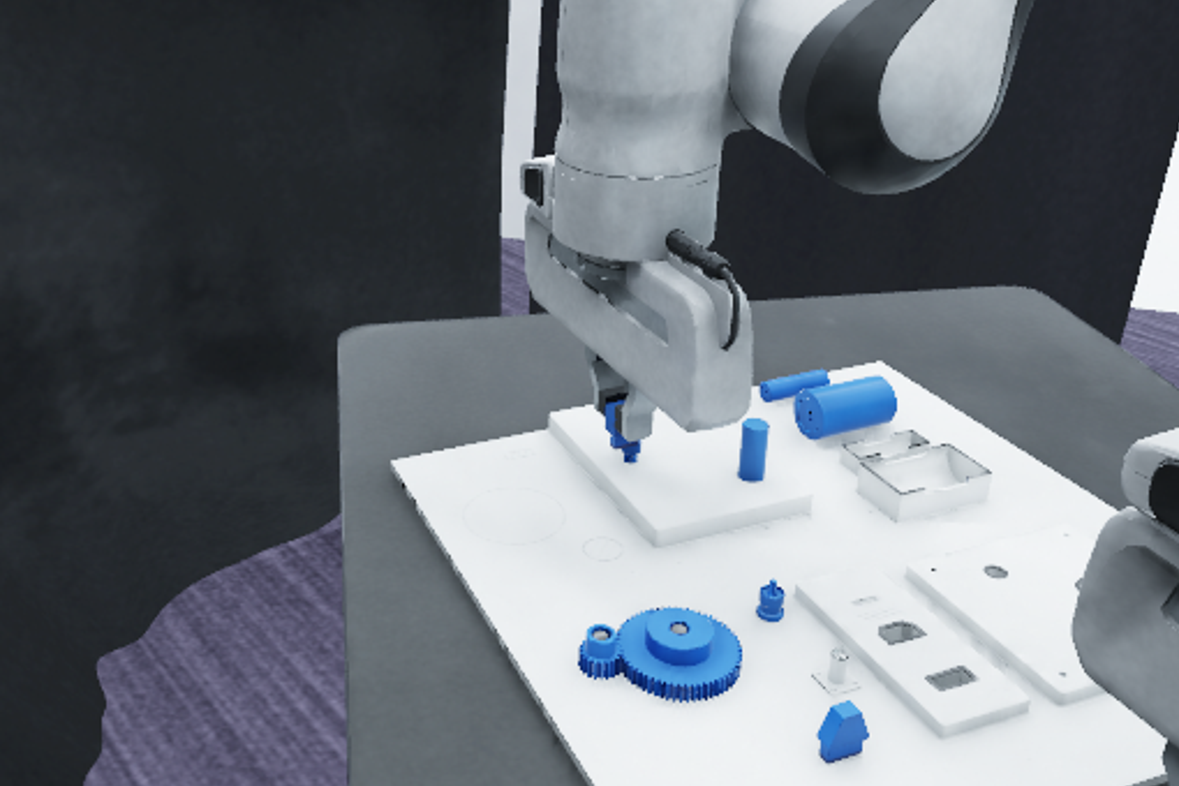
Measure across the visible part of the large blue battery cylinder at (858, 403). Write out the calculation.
Real size ≈ 6.5 cm
Edges: (795, 418), (894, 395)
Size in the image = √((894 - 795)² + (418 - 395)²) = 102 px
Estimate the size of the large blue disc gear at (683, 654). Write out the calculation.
Real size ≈ 5.9 cm
Edges: (622, 654), (742, 654)
Size in the image = 742 - 622 = 120 px
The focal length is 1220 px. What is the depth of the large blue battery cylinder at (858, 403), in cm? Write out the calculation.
Distance from the camera = focal length × real size / size in the image = 1220 × 6.5 / 102 = 77.7 cm
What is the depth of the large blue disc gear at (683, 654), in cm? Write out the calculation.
Distance from the camera = focal length × real size / size in the image = 1220 × 5.9 / 120 = 60.0 cm
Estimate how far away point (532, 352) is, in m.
0.962
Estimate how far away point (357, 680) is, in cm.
62.3
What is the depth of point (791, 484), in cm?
73.8
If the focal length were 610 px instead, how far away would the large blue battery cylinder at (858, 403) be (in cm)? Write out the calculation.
Distance from the camera = focal length × real size / size in the image = 610 × 6.5 / 102 = 38.9 cm
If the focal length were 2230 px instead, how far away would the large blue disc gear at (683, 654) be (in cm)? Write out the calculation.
Distance from the camera = focal length × real size / size in the image = 2230 × 5.9 / 120 = 109.6 cm
